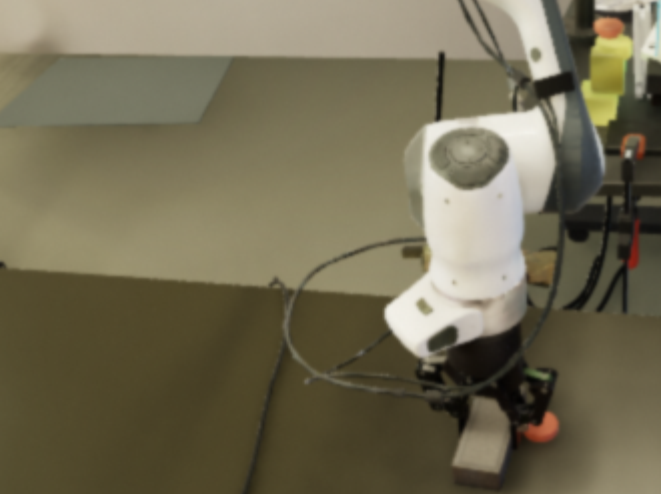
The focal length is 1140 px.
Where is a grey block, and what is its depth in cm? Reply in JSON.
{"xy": [489, 459], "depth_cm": 113.2}
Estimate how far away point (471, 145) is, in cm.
96.4
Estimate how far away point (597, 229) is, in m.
2.518
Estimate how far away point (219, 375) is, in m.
1.313
